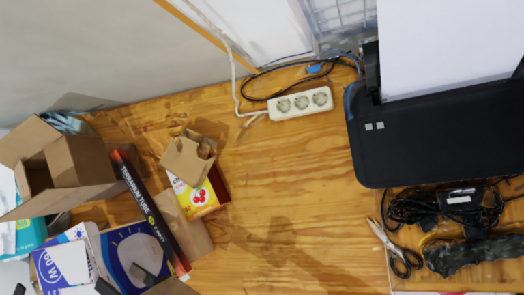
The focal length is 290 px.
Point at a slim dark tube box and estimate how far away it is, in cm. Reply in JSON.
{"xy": [152, 213], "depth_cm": 75.7}
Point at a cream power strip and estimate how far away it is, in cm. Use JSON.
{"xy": [298, 104], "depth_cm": 72.9}
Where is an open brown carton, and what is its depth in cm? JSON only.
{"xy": [44, 174], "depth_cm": 82.1}
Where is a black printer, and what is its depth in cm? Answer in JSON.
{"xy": [487, 131], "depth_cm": 51.1}
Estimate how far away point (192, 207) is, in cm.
77.2
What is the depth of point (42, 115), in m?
0.954
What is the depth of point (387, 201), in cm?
67.3
